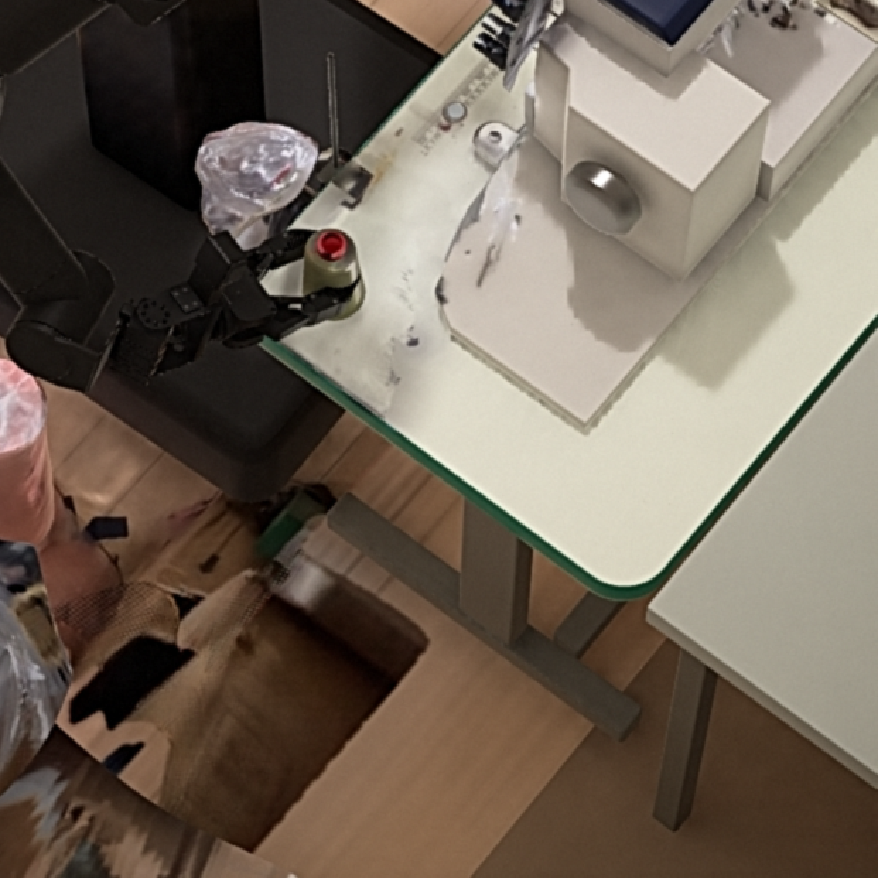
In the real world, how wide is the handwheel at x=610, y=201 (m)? 0.09 m
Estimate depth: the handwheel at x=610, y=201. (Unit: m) 4.42 m
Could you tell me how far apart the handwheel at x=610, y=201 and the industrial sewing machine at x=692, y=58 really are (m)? 0.17 m
